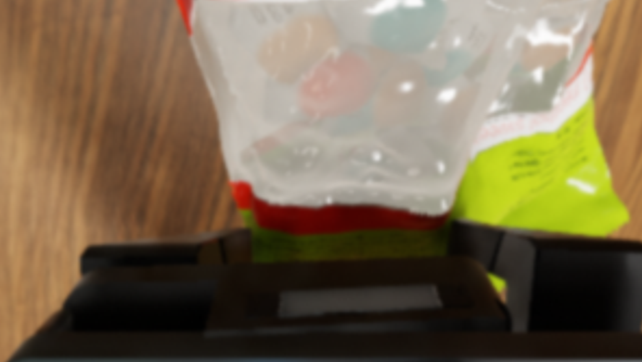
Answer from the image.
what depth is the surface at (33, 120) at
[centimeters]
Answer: ~19.5 centimeters
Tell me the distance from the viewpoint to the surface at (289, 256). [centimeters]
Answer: ~17.6 centimeters
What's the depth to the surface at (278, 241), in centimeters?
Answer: ~17.3 centimeters
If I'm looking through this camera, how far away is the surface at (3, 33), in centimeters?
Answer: ~17.9 centimeters
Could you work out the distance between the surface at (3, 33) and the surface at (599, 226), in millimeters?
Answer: ~208 millimeters
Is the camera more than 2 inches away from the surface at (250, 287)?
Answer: yep
